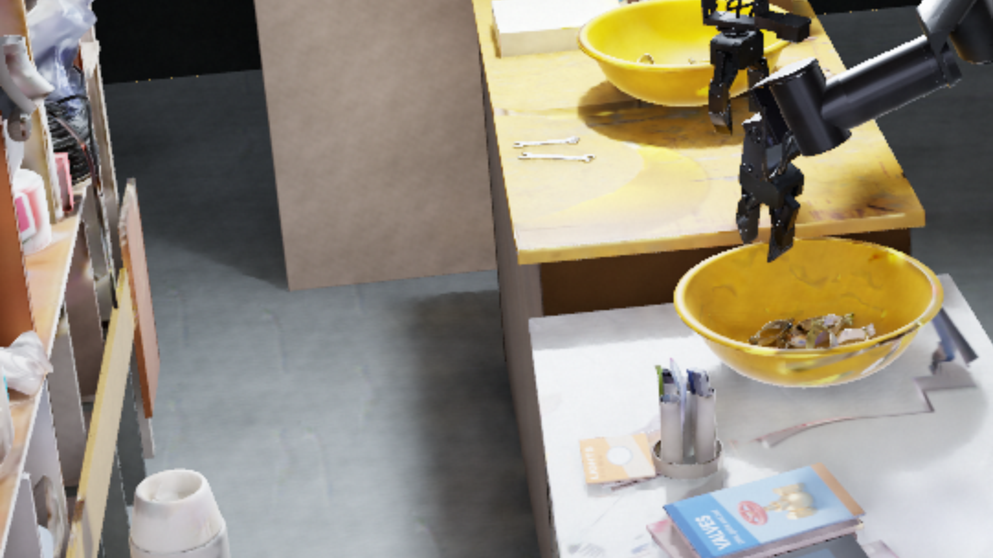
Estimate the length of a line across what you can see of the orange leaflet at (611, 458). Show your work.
Real size ≈ 9.6 cm
Opposite edges: (582, 462), (651, 454)
Size in pixels = √((651 - 582)² + (462 - 454)²) = 69 px
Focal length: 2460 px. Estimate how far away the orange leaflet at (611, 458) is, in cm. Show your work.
Distance = focal length × real size / size in pixels = 2460 × 9.6 / 69 = 342.3 cm
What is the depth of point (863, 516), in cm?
319.8
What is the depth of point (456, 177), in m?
5.830
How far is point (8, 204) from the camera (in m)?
3.766
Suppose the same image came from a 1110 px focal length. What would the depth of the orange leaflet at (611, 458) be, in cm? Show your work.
Distance = focal length × real size / size in pixels = 1110 × 9.6 / 69 = 154.4 cm
